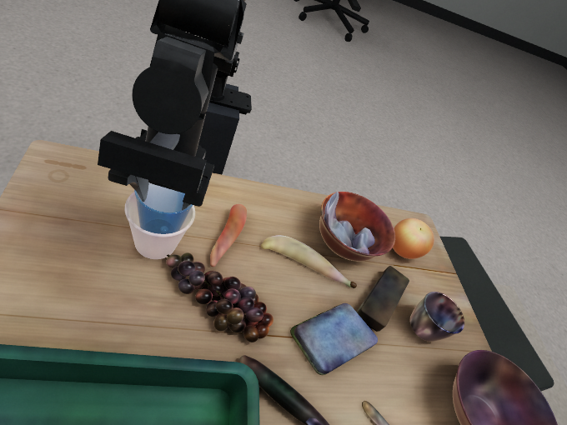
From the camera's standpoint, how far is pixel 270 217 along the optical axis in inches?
27.08

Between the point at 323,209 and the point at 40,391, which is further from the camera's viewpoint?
the point at 323,209

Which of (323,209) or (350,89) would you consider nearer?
(323,209)

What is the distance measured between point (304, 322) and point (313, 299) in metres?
0.061

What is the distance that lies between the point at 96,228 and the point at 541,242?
2015 millimetres

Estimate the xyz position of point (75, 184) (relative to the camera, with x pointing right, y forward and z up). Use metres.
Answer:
(-0.331, 0.587, 0.044)

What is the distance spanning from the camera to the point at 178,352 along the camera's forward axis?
473 mm

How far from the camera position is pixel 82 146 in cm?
124.0

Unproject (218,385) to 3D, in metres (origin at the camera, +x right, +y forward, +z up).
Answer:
(-0.079, 0.445, -0.209)

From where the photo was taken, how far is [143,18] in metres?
1.954

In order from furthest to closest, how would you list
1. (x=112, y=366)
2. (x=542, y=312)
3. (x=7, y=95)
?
(x=542, y=312)
(x=7, y=95)
(x=112, y=366)

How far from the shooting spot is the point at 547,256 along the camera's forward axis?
70.10 inches

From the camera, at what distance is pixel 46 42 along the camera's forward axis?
1543 mm

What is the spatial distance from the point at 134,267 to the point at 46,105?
3.605 ft

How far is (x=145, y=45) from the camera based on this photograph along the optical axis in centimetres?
178.9

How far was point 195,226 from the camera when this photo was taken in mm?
615

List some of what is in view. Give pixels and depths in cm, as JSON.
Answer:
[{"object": "black eraser block", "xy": [378, 306], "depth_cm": 60.5}, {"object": "blue grey sponge", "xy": [345, 331], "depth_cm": 55.9}, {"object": "red brown bowl", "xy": [350, 202], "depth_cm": 72.3}, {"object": "curved pale yellow rod", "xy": [297, 247], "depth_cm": 62.8}, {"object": "purple bowl", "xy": [522, 412], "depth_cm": 56.2}, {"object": "shiny metal cup", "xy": [427, 317], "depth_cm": 58.7}]

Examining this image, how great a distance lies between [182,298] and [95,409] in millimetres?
167
